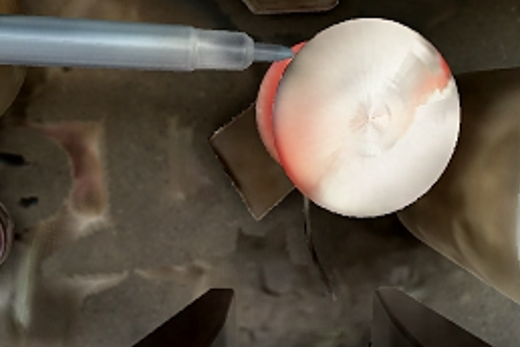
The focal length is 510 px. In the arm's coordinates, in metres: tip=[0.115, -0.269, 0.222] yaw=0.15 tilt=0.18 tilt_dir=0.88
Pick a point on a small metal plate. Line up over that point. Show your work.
Small metal plate: at (271, 182)
Going straight down, the gripper lands at: (250, 187)
Error right in the picture ≈ 0.008 m
Error up in the picture ≈ 0.002 m
Picture right, in the arm's axes = (cos(yaw), sin(yaw)) = (cos(0.15), sin(0.15)) = (0.989, 0.149)
Picture up, in the arm's axes = (-sin(yaw), cos(yaw)) = (-0.149, 0.989)
Move = error right · picture right + error up · picture up = 0.008 · (0.989, 0.149) + 0.002 · (-0.149, 0.989) = (0.008, 0.003) m
New position = tip + move = (0.115, -0.269) + (0.008, 0.003) = (0.123, -0.266) m
Length of the move = √(0.008² + 0.003²) = 0.009 m
Already lined up (within 0.02 m)? 0.009 < 0.02, so yes
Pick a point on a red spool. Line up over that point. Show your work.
Red spool: at (329, 99)
Going straight down, the gripper lands at: (250, 187)
Error right in the picture ≈ 0.018 m
Error up in the picture ≈ 0.036 m
Picture right, in the arm's axes = (cos(yaw), sin(yaw)) = (cos(0.15), sin(0.15)) = (0.989, 0.149)
Picture up, in the arm's axes = (-sin(yaw), cos(yaw)) = (-0.149, 0.989)
Move = error right · picture right + error up · picture up = 0.018 · (0.989, 0.149) + 0.036 · (-0.149, 0.989) = (0.012, 0.038) m
New position = tip + move = (0.115, -0.269) + (0.012, 0.038) = (0.127, -0.231) m
Length of the move = √(0.012² + 0.038²) = 0.040 m
Already lined up (within 0.02 m)? 0.040 ≥ 0.02, so no
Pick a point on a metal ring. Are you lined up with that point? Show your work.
Metal ring: at (1, 216)
Going straight down, the gripper lands at: (250, 187)
Error right in the picture ≈ -0.094 m
Error up in the picture ≈ -0.009 m
Picture right, in the arm's axes = (cos(yaw), sin(yaw)) = (cos(0.15), sin(0.15)) = (0.989, 0.149)
Picture up, in the arm's axes = (-sin(yaw), cos(yaw)) = (-0.149, 0.989)
Move = error right · picture right + error up · picture up = -0.094 · (0.989, 0.149) + (-0.009) · (-0.149, 0.989) = (-0.092, -0.023) m
New position = tip + move = (0.115, -0.269) + (-0.092, -0.023) = (0.023, -0.292) m
Length of the move = √((-0.092)² + (-0.023)²) = 0.095 m
Lined up (within 0.02 m)? 0.095 ≥ 0.02, so no
